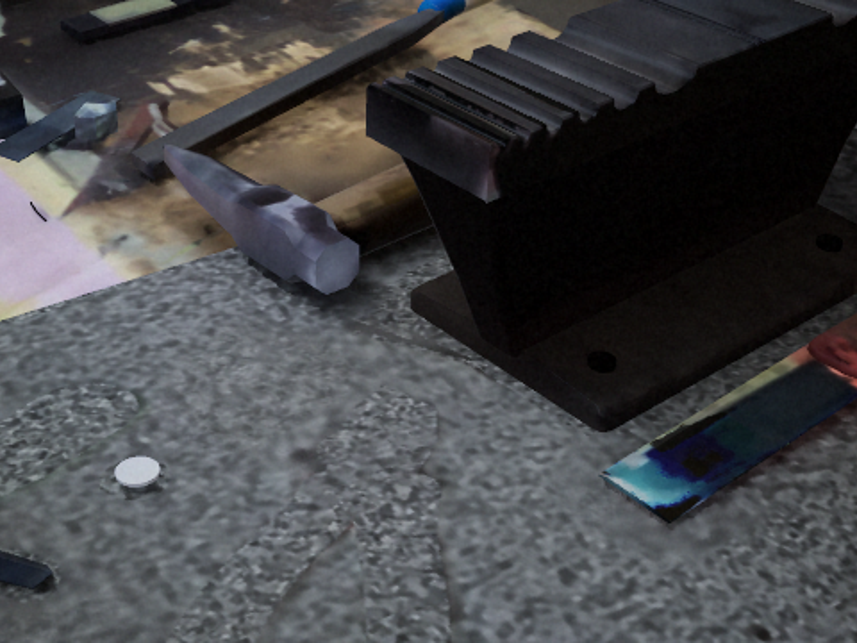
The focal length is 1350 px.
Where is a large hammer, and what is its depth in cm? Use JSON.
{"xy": [343, 225], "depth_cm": 54.8}
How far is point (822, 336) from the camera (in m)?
0.501
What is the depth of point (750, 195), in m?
0.542
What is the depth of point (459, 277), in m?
0.488
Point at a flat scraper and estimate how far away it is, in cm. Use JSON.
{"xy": [807, 386], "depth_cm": 48.3}
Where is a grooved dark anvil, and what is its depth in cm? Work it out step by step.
Location: (659, 234)
Opposite edges: (591, 10), (712, 373)
Size in the image = √((712 − 591)² + (373 − 10)²) = 383 px
Actual size ≈ 13.9 cm
Depth = focal length × actual size / size in the image = 1350 × 13.9 / 383 = 49.0 cm
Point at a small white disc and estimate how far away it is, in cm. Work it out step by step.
Location: (129, 475)
Opposite edges: (114, 472), (160, 472)
Size in the image = 160 − 114 = 46 px
Actual size ≈ 1.6 cm
Depth = focal length × actual size / size in the image = 1350 × 1.6 / 46 = 47.0 cm
